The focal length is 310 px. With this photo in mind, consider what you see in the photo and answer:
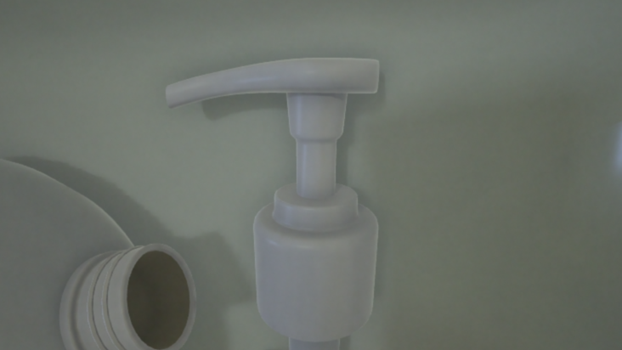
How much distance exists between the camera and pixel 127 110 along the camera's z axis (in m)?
0.077

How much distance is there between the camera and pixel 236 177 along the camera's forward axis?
0.082m

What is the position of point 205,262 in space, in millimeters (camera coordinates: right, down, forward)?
(-31, 26, 92)

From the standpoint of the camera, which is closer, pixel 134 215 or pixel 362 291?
pixel 362 291

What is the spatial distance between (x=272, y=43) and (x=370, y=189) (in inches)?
1.62

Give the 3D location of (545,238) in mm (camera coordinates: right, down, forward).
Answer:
(50, 14, 68)

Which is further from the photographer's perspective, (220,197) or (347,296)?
(220,197)

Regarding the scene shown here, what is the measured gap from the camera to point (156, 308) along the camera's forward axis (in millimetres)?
75

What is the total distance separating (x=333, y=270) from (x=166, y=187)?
5.2cm

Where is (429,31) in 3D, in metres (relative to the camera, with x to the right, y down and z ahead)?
(0.024, -0.029, 0.064)

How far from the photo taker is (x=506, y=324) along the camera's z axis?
7.7 centimetres

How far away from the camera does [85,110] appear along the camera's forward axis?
0.077 meters

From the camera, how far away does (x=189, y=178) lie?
0.273 feet

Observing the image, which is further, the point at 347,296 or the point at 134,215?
the point at 134,215

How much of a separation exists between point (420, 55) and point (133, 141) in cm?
7.2

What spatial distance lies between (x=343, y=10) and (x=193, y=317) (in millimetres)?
75

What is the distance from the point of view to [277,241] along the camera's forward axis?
2.39 inches

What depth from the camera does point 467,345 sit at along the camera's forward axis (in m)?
0.084

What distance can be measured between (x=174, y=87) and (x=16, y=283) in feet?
0.142

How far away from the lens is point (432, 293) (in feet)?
0.277

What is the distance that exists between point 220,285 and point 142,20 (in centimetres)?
7.2
